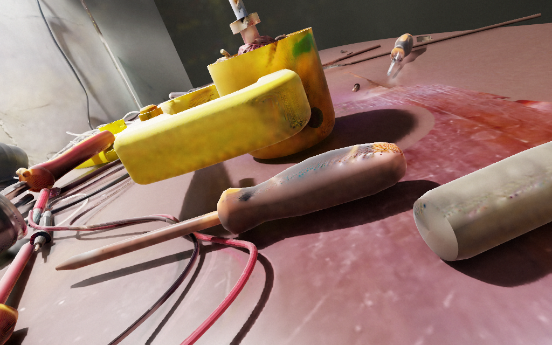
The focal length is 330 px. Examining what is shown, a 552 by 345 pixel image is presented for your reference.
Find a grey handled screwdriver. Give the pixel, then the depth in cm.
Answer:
(491,209), 9.9 cm

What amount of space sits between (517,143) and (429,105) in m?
0.093

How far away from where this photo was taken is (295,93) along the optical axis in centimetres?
17.9

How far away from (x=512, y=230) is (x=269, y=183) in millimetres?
97

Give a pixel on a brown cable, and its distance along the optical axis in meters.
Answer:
(480, 29), 0.427 meters

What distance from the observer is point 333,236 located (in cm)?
14.5

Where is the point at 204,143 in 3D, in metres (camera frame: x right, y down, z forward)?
(-0.038, -0.016, 0.176)

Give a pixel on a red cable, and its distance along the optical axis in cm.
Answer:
[235, 290], 11.9 cm

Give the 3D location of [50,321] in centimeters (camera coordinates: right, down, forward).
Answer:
(-10.8, 7.2, 15.7)

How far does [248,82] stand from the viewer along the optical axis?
21.8 centimetres

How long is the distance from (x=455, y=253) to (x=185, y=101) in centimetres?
25.3

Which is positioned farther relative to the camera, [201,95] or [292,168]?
[201,95]

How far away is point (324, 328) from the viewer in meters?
0.104

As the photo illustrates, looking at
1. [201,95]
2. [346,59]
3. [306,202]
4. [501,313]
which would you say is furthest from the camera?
[346,59]

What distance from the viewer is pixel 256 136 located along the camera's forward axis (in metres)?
0.175

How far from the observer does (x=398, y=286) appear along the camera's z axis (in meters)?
0.110

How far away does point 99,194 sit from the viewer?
32.8cm

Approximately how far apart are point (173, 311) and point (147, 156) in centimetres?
8.5

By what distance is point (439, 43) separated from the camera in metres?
0.446

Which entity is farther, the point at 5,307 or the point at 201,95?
the point at 201,95
